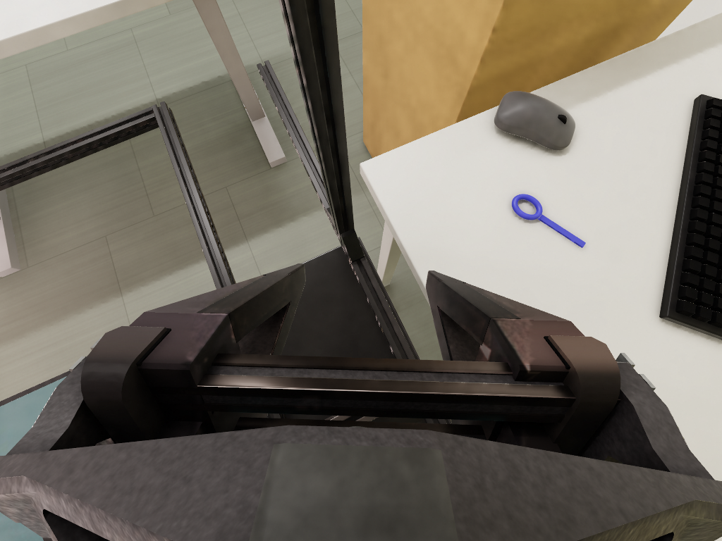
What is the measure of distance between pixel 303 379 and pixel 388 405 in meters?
0.023

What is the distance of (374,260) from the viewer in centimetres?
118.0

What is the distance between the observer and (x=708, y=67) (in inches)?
19.39

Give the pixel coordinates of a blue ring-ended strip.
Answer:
(536, 215)

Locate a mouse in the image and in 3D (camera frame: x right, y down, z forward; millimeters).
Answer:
(534,113), at (242, -220, 432)

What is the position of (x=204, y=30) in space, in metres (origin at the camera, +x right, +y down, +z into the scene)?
(-0.747, -1.143, 1.474)

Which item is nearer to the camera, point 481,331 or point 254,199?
point 481,331

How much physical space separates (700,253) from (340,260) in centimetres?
46.1

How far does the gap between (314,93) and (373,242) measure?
1033 millimetres

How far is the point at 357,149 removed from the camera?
4.271ft

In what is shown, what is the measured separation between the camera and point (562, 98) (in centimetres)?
48.1

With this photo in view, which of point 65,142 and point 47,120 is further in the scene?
point 47,120

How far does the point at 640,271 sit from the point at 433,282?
418mm

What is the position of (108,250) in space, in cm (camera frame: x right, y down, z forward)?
(-98.0, -7.8, 120.3)

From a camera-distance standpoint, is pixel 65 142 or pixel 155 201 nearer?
pixel 65 142

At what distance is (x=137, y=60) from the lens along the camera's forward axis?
1.433 m

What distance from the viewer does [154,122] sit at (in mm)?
467

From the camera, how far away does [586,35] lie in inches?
21.82

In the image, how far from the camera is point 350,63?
1.414 metres
